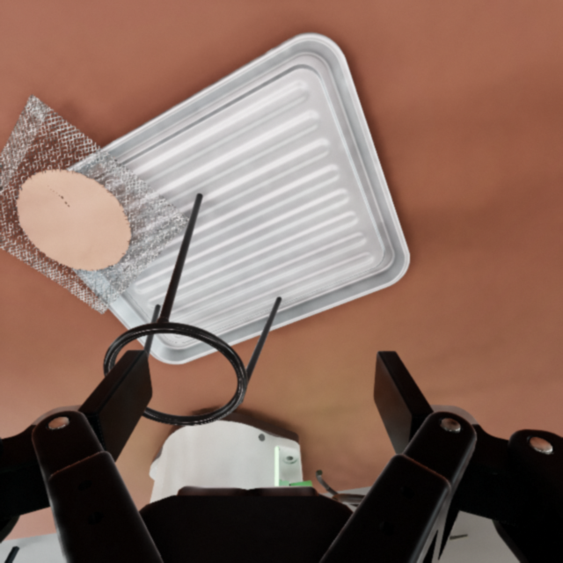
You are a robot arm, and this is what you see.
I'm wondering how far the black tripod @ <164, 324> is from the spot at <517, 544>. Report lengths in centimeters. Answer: 16
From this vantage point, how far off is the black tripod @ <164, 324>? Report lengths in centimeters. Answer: 18
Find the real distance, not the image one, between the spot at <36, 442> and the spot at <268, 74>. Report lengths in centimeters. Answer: 23
